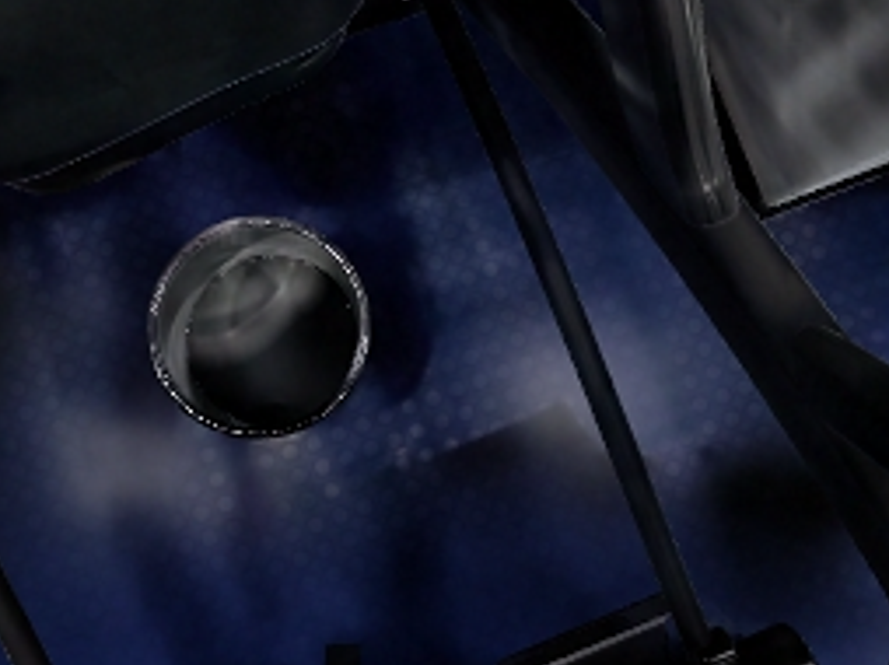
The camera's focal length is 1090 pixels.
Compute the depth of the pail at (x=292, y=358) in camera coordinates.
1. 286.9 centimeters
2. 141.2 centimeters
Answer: 2.
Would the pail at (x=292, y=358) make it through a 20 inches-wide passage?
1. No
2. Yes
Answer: 2.
